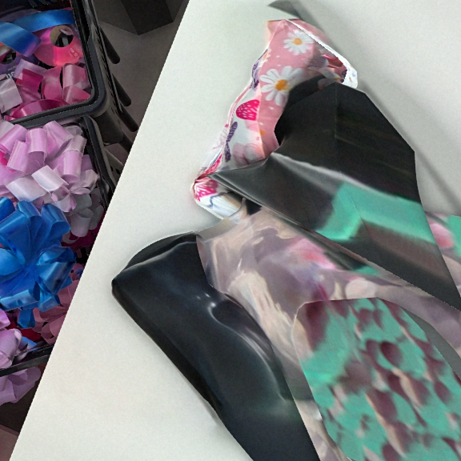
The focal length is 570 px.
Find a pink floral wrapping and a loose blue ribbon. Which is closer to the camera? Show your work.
Pink floral wrapping: at (275, 81), depth ≈ 51.7 cm
Loose blue ribbon: at (16, 33), depth ≈ 87.6 cm
Comparison: 51.7 < 87.6
Closer: pink floral wrapping
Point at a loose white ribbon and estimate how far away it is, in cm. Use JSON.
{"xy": [6, 87], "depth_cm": 87.3}
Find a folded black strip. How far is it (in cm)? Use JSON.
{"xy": [361, 203], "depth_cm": 46.8}
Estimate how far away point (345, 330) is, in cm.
45.7
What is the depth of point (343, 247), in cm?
47.8
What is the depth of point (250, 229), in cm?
48.8
